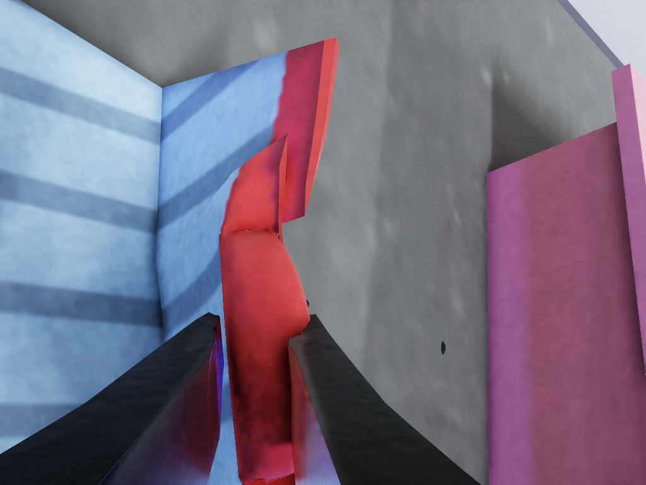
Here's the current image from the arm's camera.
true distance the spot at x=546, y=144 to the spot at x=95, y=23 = 268 millimetres.
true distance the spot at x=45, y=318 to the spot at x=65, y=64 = 67 millimetres.
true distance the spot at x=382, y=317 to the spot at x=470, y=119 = 132 millimetres.
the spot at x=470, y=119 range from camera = 333 millimetres.
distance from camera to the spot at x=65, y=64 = 178 millimetres.
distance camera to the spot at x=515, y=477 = 256 millimetres.
